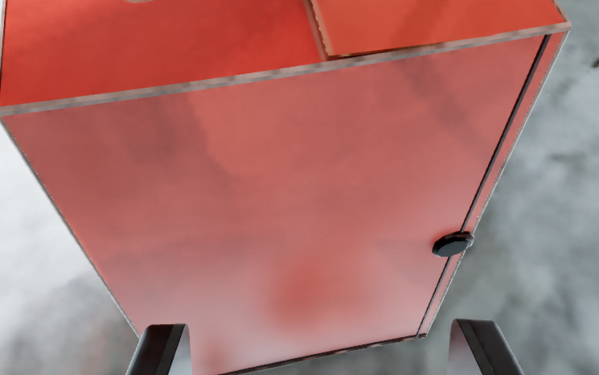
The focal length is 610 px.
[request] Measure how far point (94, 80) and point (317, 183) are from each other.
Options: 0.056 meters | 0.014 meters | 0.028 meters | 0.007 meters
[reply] 0.056 meters
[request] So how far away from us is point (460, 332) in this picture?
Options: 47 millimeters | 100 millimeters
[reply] 100 millimeters
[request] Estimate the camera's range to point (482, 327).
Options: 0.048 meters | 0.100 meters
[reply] 0.100 meters
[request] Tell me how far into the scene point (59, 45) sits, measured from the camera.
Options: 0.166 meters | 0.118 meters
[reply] 0.118 meters
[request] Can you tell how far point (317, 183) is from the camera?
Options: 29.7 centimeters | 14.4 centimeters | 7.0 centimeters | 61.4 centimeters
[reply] 14.4 centimeters
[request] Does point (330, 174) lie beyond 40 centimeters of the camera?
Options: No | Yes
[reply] No
